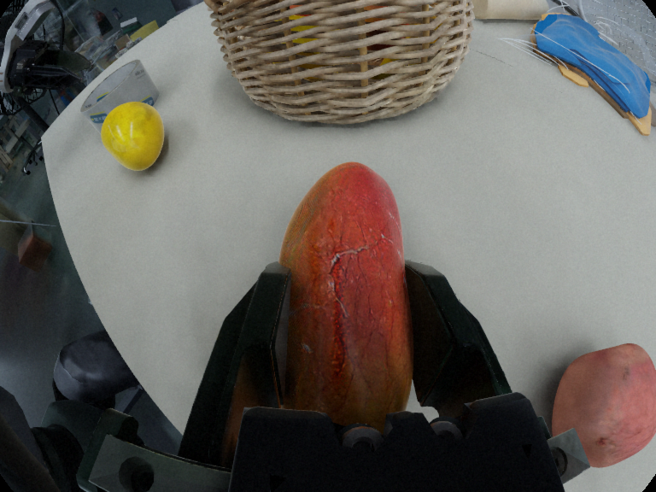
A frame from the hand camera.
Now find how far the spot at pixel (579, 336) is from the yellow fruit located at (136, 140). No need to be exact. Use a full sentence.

The distance of the yellow fruit located at (136, 140) from the spot at pixel (579, 336) is about 12 in.

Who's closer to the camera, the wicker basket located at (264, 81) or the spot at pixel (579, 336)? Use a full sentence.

Between the wicker basket located at (264, 81) and the spot at pixel (579, 336), the lens is nearest to the spot at pixel (579, 336).

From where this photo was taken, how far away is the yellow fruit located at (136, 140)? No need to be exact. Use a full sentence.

Along the camera's viewing axis, the yellow fruit located at (136, 140) is 6 in out.

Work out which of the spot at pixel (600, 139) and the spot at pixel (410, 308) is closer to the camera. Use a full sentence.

Depth-wise, of the spot at pixel (600, 139) and the spot at pixel (410, 308), the nearer is the spot at pixel (410, 308).

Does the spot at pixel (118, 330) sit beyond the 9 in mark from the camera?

No.

